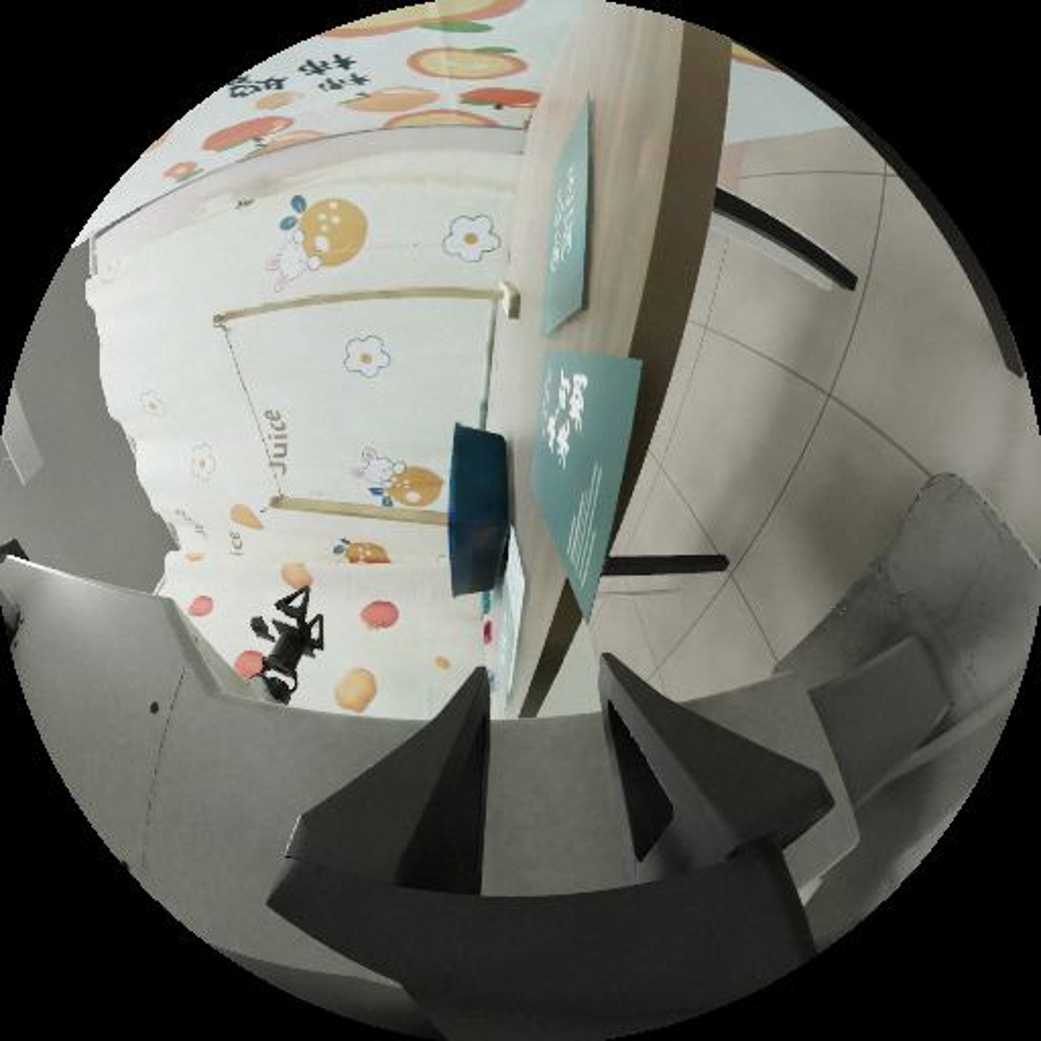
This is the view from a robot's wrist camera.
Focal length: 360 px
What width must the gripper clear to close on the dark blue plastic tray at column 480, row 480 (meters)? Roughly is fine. 0.06 meters.
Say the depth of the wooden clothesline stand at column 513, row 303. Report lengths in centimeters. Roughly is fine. 35 centimeters.
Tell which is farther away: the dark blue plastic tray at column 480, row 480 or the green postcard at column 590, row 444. The dark blue plastic tray.
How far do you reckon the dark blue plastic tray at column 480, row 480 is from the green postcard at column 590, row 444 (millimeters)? 248 millimeters.
